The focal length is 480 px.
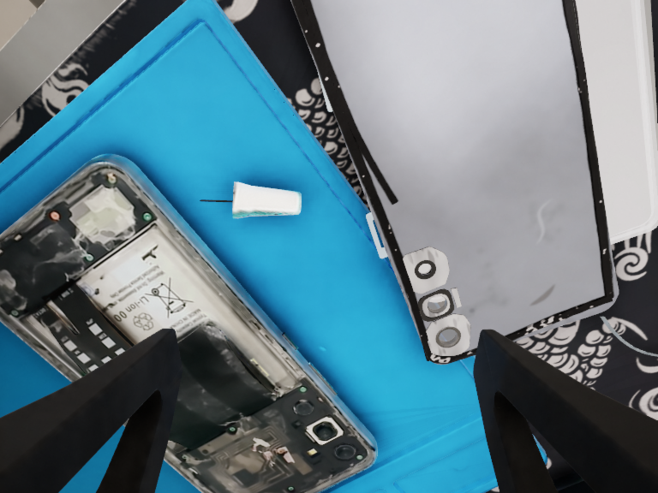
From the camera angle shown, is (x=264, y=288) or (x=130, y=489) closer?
(x=130, y=489)

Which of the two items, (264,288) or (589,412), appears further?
(264,288)

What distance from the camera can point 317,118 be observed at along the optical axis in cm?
15.4

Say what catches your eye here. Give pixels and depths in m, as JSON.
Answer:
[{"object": "white cap", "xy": [251, 198], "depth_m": 0.152}]

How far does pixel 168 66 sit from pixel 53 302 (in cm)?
9.2

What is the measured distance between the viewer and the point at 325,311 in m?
0.18

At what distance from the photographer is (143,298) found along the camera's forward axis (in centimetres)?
17.0

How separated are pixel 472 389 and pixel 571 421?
132 mm

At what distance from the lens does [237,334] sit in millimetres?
177

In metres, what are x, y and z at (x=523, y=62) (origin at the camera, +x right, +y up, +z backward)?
(0.056, 0.052, -0.137)

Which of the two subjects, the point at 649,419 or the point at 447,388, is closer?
the point at 649,419

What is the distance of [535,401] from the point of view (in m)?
0.09

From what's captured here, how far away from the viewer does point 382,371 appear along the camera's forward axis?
0.642ft

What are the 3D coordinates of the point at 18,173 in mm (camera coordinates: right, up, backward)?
(-101, 24, -157)

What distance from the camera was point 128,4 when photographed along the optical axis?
14.0 centimetres

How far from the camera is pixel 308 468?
0.21m

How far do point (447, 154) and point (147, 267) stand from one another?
0.348ft

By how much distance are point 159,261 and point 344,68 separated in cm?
8.8
